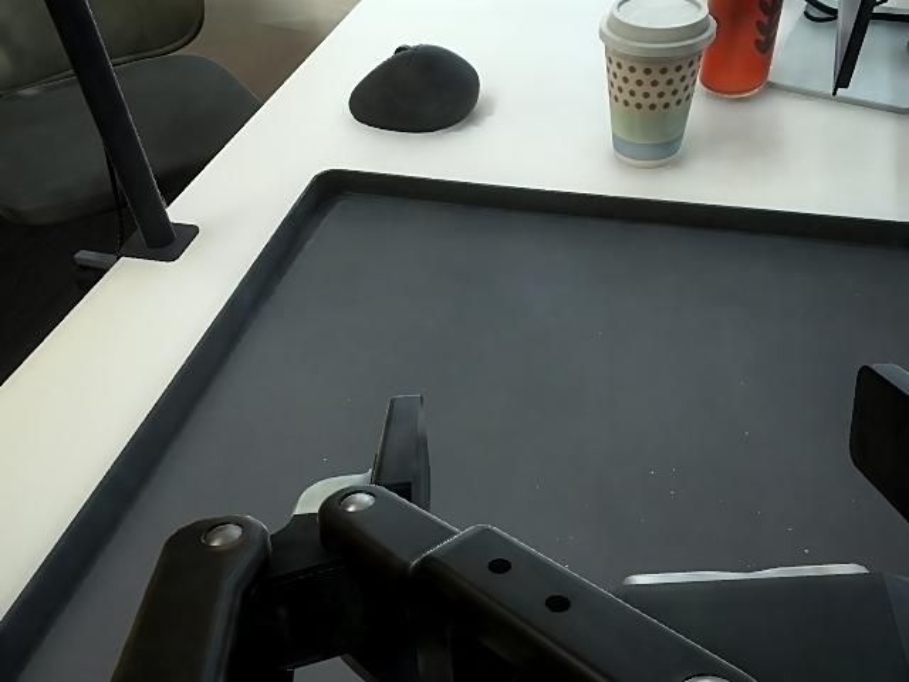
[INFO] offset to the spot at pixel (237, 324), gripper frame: Left: 192 millimetres, down: 114 millimetres, forward: 362 millimetres.
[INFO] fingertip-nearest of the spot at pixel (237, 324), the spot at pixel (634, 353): The spot at pixel (634, 353).
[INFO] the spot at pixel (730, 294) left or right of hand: Right.
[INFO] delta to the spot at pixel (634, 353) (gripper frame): Right: 80 millimetres, down: 118 millimetres, forward: 320 millimetres.
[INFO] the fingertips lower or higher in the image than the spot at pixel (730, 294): Lower.
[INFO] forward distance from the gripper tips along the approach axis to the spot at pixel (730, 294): 367 millimetres.
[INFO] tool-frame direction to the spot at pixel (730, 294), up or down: Down.
